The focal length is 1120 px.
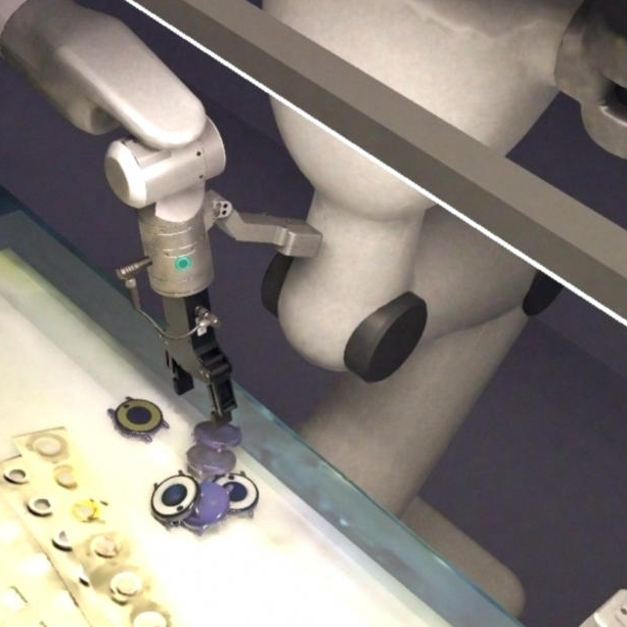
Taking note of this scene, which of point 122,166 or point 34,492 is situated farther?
point 34,492

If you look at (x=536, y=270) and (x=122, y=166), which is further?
(x=536, y=270)

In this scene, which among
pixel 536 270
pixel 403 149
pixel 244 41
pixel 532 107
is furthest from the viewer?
pixel 536 270

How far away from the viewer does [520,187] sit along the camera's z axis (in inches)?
22.41

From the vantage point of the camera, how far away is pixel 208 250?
0.974 meters

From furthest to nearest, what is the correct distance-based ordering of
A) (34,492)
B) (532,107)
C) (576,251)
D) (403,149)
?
(34,492) → (532,107) → (403,149) → (576,251)

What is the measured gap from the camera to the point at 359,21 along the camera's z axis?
0.893 meters

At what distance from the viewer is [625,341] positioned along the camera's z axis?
8.684 feet

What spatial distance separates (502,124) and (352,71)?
0.314 metres

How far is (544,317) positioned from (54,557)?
73.64 inches

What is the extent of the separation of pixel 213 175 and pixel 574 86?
300mm

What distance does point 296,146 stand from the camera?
3.336 ft

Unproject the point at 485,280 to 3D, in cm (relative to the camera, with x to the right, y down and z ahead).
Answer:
(19.5, -3.7, 127.6)

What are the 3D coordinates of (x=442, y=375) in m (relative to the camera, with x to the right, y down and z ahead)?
(0.159, 0.077, 1.389)

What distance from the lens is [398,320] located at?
3.687ft

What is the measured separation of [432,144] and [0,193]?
90.7 cm

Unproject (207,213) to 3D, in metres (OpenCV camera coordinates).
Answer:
(-0.091, -0.086, 0.960)

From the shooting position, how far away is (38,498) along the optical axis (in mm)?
1016

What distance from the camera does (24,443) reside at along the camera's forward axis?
1065 millimetres

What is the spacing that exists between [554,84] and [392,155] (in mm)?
349

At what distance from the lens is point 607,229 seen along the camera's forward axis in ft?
1.817

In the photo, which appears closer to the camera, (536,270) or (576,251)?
(576,251)

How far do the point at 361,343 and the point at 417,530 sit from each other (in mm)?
668
